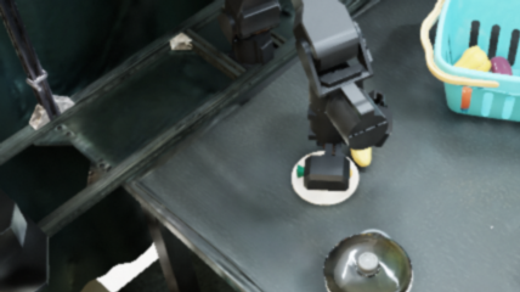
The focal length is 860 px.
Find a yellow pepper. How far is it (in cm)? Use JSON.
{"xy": [475, 59], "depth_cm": 134.8}
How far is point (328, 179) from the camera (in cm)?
113.6
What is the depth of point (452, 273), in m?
1.18
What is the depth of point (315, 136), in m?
1.17
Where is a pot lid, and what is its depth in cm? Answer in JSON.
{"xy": [348, 276], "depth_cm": 110.6}
